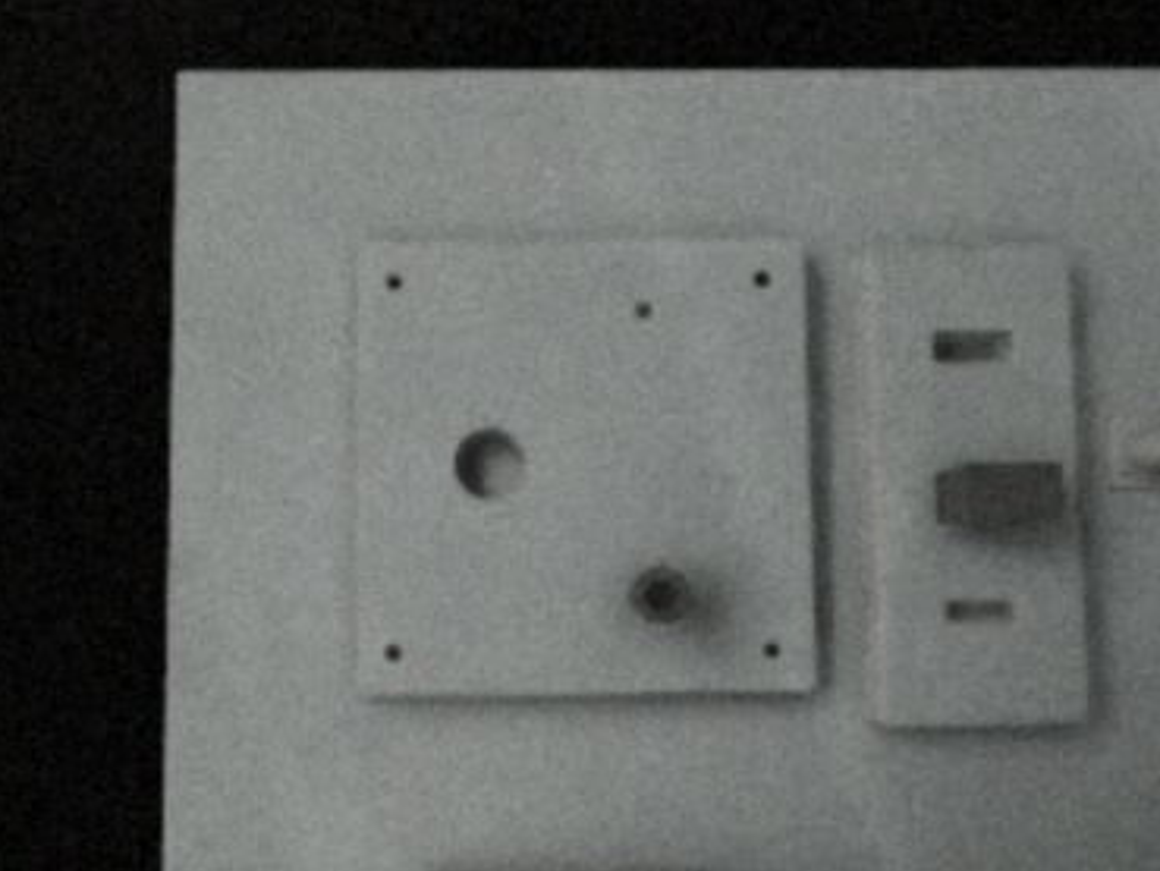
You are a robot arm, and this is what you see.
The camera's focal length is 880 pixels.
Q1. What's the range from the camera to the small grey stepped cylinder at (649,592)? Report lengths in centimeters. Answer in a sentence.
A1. In camera coordinates, the small grey stepped cylinder at (649,592) has a depth of 19.6 cm.

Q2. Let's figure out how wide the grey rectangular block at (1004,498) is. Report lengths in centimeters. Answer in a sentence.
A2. Edge to edge, the grey rectangular block at (1004,498) spans 1.4 cm.

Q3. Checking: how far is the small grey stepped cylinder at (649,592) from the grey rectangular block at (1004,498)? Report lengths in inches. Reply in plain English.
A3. Straight-line distance, the small grey stepped cylinder at (649,592) to the grey rectangular block at (1004,498): 3.2 in.

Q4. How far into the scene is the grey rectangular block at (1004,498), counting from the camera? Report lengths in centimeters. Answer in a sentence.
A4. The camera is separated from the grey rectangular block at (1004,498) by 19.7 cm.

